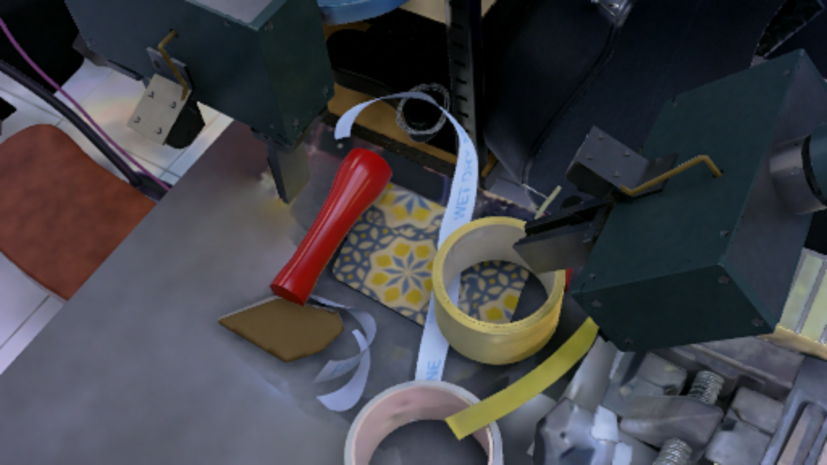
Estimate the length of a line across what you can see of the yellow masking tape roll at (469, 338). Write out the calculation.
Physical size ≈ 10.0 cm
Opposite edges: (498, 216), (498, 364)
Size in the image = 364 − 216 = 148 px
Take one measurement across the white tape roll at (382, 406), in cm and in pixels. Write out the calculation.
Physical size ≈ 7.5 cm
Opposite edges: (345, 444), (453, 384)
Size in the image = √((453 − 345)² + (444 − 384)²) = 124 px
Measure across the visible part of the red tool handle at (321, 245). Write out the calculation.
Physical size ≈ 12.9 cm
Opposite edges: (289, 301), (376, 153)
Size in the image = √((376 − 289)² + (301 − 153)²) = 172 px
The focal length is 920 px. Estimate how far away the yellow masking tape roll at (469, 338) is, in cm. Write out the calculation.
Distance from the camera = focal length × physical size ÷ size in the image = 920 × 10.0 ÷ 148 = 62.2 cm
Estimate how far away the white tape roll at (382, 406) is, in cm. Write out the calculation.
Distance from the camera = focal length × physical size ÷ size in the image = 920 × 7.5 ÷ 124 = 55.6 cm
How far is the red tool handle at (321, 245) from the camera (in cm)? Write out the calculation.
Distance from the camera = focal length × physical size ÷ size in the image = 920 × 12.9 ÷ 172 = 69.0 cm
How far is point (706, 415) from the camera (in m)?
0.503
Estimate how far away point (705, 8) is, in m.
1.379
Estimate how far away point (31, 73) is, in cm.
184.7
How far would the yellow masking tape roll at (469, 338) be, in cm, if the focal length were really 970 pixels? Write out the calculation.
Distance from the camera = focal length × physical size ÷ size in the image = 970 × 10.0 ÷ 148 = 65.5 cm
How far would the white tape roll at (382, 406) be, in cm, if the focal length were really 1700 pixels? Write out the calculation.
Distance from the camera = focal length × physical size ÷ size in the image = 1700 × 7.5 ÷ 124 = 102.8 cm
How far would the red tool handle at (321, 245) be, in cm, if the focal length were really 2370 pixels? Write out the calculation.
Distance from the camera = focal length × physical size ÷ size in the image = 2370 × 12.9 ÷ 172 = 177.8 cm
